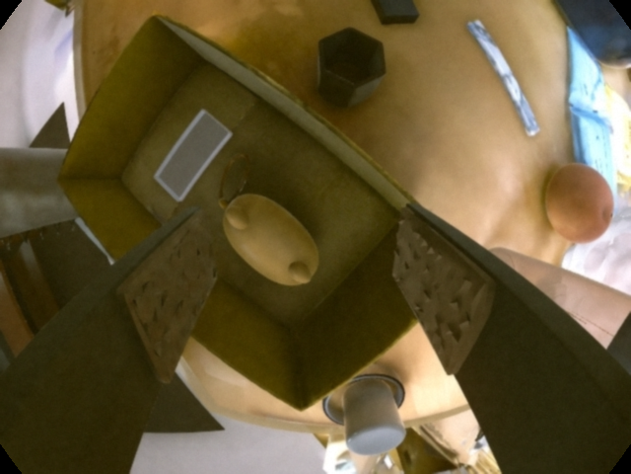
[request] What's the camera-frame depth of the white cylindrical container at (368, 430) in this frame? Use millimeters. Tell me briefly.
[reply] Depth: 160 mm.
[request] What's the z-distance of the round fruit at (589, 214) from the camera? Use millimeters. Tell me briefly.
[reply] 125 mm, roughly.
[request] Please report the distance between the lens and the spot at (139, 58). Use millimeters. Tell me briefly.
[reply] Roughly 106 mm from the viewpoint.
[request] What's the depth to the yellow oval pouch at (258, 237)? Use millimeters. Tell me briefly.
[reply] Somewhere near 133 mm.
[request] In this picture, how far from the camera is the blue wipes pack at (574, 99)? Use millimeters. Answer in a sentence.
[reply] It's about 149 mm away.
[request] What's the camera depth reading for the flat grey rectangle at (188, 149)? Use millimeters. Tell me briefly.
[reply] Estimated at 164 mm.
